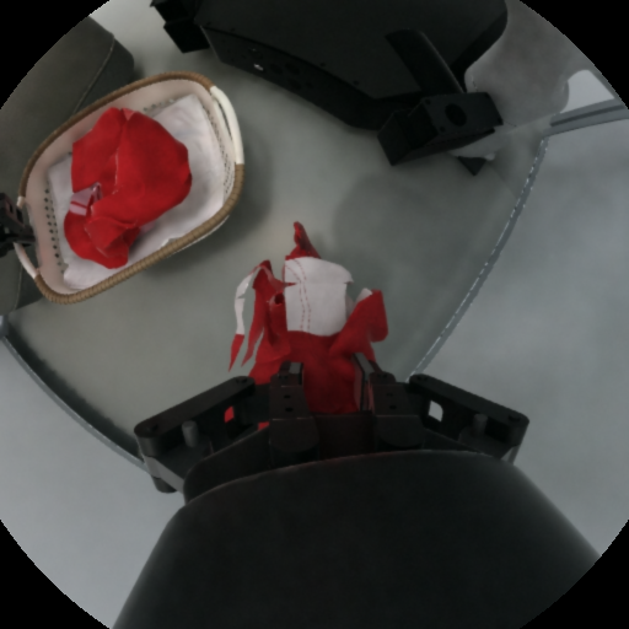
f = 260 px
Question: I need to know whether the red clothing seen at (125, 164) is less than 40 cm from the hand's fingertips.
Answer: yes

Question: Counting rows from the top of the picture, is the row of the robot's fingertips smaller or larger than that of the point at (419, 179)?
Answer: larger

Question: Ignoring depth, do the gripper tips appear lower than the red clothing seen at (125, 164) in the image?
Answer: yes

